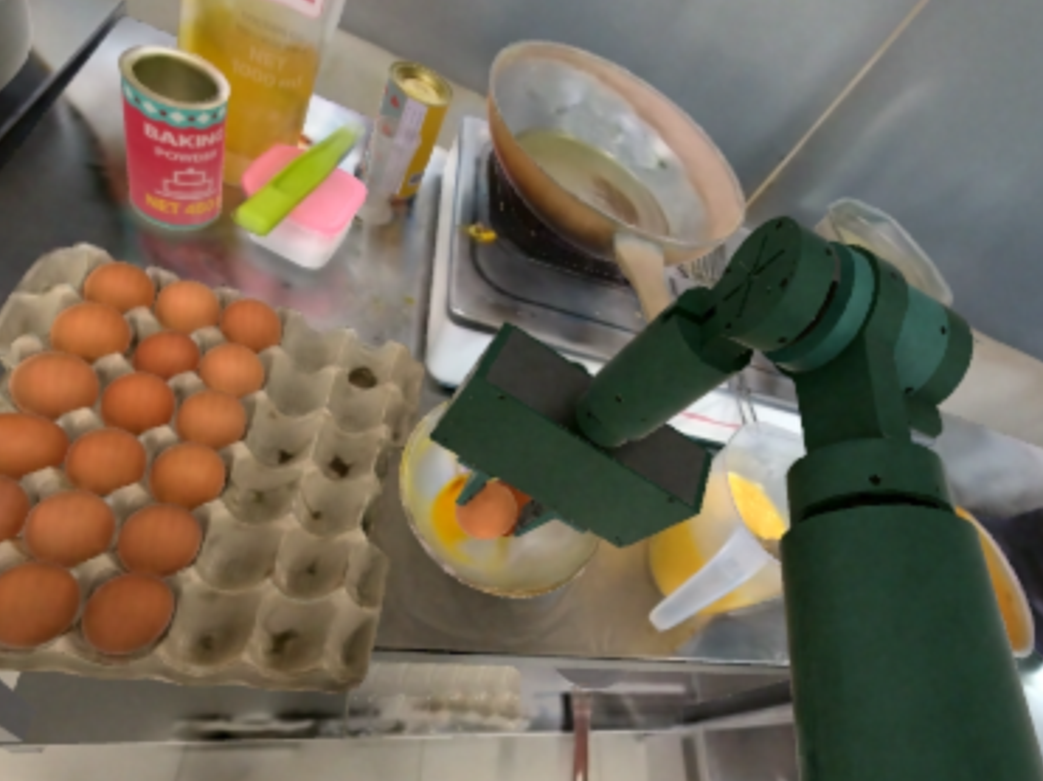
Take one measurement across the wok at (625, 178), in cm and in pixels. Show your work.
Real size ≈ 30.0 cm
Opposite edges: (497, 56), (705, 253)
Size in pixels = sqrt((705 - 497)^2 + (253 - 56)^2) = 286 px
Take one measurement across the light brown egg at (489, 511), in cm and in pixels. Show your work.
Real size ≈ 4.6 cm
Opposite edges: (464, 530), (513, 494)
Size in pixels = sqrt((513 - 464)^2 + (530 - 494)^2) = 61 px
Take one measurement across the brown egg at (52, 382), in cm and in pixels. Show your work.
Real size ≈ 4.2 cm
Opposite edges: (40, 354), (65, 412)
Size in pixels = sqrt((65 - 40)^2 + (412 - 354)^2) = 63 px
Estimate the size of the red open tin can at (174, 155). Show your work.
Real size ≈ 15.4 cm
Opposite edges: (174, 48), (174, 229)
Size in pixels = 229 - 48 = 181 px
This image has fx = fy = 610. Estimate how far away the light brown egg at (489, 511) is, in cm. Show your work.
Depth = focal length * real size / size in pixels = 610 * 4.6 / 61 = 46.0 cm
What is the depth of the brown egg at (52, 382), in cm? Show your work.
Depth = focal length * real size / size in pixels = 610 * 4.2 / 63 = 40.7 cm
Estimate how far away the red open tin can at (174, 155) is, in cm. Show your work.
Depth = focal length * real size / size in pixels = 610 * 15.4 / 181 = 51.9 cm
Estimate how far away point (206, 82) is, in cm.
52.8
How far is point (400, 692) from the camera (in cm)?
102.4
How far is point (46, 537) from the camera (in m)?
0.367
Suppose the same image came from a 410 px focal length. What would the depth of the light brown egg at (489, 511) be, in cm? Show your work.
Depth = focal length * real size / size in pixels = 410 * 4.6 / 61 = 30.9 cm
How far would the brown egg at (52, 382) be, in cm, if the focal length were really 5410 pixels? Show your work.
Depth = focal length * real size / size in pixels = 5410 * 4.2 / 63 = 360.7 cm
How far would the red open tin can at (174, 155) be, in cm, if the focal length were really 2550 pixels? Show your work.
Depth = focal length * real size / size in pixels = 2550 * 15.4 / 181 = 217.0 cm
